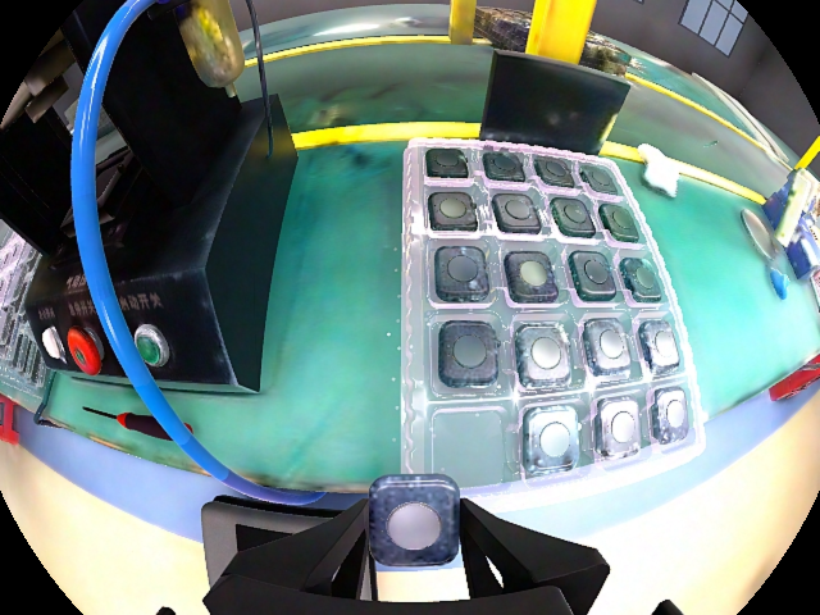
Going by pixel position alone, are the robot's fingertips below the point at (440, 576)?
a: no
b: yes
a
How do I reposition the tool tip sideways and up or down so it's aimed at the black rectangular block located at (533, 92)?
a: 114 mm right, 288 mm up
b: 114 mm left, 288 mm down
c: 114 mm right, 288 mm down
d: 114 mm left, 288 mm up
a
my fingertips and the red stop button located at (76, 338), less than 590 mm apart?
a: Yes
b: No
a
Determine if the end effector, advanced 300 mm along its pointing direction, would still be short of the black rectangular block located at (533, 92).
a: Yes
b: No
b
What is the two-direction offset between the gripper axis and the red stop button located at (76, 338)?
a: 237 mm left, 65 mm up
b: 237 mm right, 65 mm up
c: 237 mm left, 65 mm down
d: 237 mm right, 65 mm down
a
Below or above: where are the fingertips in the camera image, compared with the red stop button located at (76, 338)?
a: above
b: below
b
